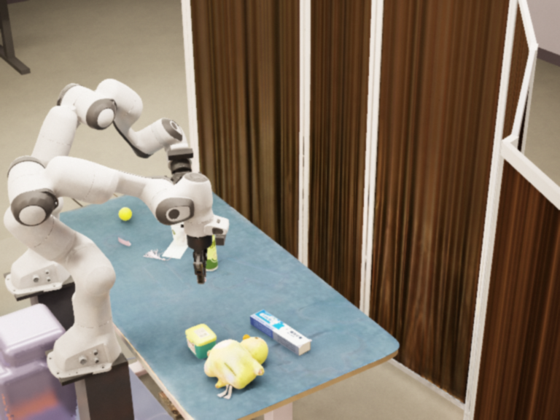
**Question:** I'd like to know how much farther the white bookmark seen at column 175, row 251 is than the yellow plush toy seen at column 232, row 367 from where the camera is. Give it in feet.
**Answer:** Roughly 2.3 ft.

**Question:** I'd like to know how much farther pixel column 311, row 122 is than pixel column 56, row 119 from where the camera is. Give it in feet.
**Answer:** Roughly 3.3 ft.

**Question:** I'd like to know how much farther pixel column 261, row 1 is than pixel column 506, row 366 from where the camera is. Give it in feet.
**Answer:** Roughly 6.1 ft.

